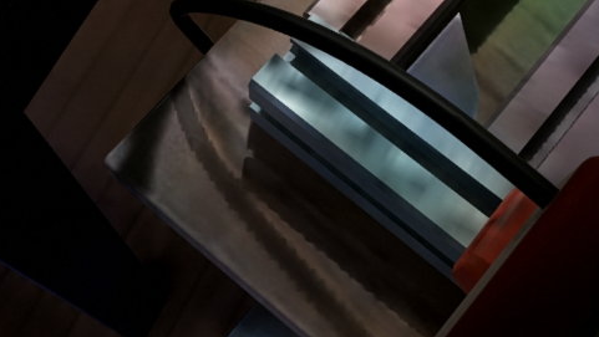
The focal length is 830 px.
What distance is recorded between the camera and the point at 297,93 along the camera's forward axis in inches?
11.47

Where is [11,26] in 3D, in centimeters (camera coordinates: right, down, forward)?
(-12.1, -6.0, 33.9)

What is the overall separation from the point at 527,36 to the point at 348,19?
0.284 ft

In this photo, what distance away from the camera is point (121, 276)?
0.766m

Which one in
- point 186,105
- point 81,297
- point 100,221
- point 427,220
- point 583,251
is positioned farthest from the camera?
point 81,297

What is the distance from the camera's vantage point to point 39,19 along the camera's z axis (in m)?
0.400

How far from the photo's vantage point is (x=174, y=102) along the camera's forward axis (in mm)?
330

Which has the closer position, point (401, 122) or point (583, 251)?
point (583, 251)

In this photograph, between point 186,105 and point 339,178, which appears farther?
point 186,105

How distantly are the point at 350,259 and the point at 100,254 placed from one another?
398 mm

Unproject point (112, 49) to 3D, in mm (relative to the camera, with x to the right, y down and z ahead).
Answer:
(-264, -169, 1146)

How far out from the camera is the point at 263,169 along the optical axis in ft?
1.059

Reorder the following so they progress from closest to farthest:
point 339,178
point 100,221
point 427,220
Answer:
point 427,220 < point 339,178 < point 100,221

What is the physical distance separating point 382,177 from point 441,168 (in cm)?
2.6

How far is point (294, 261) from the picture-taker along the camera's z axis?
1.025 feet

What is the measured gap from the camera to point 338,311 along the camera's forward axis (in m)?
0.308

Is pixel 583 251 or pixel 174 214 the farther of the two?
pixel 174 214

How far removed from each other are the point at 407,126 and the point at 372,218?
0.150 ft

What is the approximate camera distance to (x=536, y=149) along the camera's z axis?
30.0 cm

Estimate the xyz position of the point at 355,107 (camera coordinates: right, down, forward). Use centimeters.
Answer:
(2.0, -2.2, 30.2)

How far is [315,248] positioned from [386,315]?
35mm

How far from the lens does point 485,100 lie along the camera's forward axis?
0.335 metres

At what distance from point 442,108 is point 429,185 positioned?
52mm
